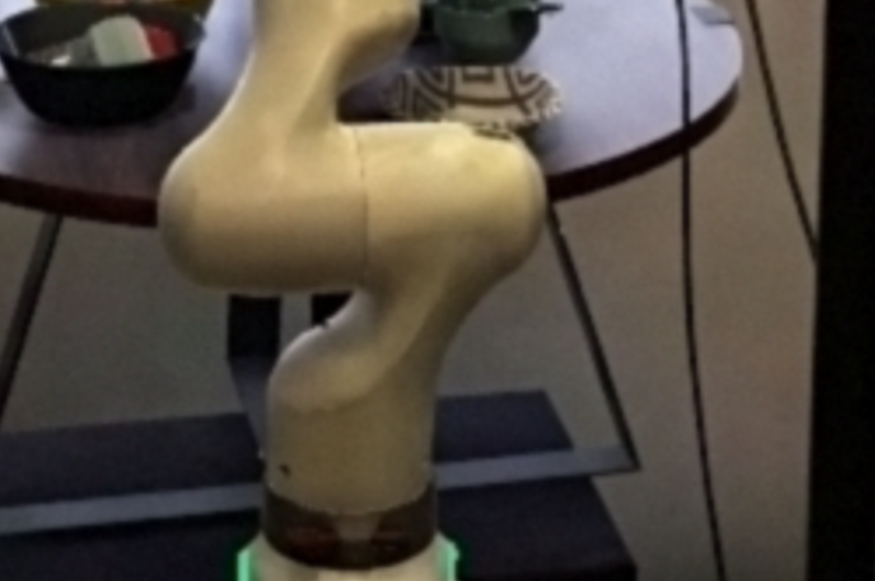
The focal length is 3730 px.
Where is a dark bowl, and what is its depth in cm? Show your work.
Location: (78, 85)
Endpoints: (0, 64), (191, 64)
Span in the image = 191 - 0 = 191 px
Actual span ≈ 15.2 cm
Distance = focal length · actual span / span in the image = 3730 · 15.2 / 191 = 296.8 cm
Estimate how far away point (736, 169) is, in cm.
409.9
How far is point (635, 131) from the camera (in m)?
3.02
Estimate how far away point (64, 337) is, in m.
4.09
